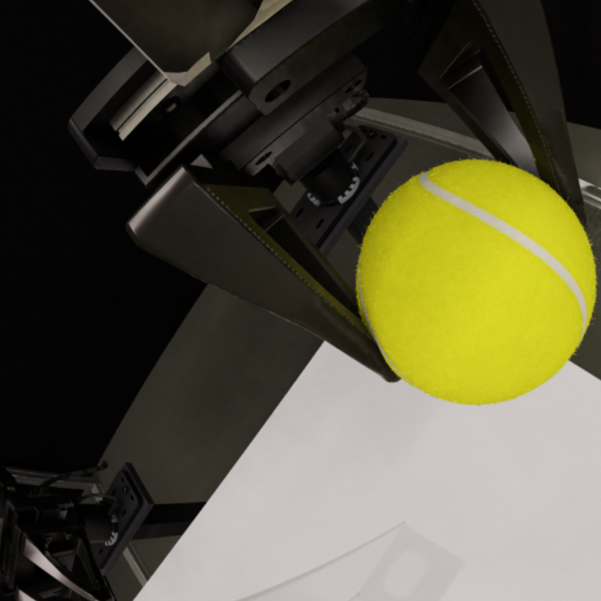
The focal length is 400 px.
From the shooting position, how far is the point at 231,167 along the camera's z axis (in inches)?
4.22

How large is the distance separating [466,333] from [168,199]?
2.52 inches

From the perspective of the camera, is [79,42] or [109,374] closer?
[79,42]

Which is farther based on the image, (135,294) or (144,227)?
(135,294)

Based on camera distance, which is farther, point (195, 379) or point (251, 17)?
point (195, 379)

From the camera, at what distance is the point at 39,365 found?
1.24 metres

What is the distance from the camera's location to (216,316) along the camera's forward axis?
1.52 meters

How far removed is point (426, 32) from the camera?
8.6cm

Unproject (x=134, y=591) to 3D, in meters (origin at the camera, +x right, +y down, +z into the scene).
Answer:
(-0.750, 1.249, 1.297)

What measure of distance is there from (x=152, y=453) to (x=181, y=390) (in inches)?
11.99

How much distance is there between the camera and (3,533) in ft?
0.70

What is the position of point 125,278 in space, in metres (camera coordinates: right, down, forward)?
(-0.635, -0.074, 1.340)

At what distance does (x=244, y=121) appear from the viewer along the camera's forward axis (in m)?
0.10

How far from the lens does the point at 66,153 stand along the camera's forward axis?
3.265ft

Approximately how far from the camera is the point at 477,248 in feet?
0.23

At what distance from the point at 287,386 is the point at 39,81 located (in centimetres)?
118.5

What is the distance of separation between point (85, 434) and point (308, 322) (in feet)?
5.98
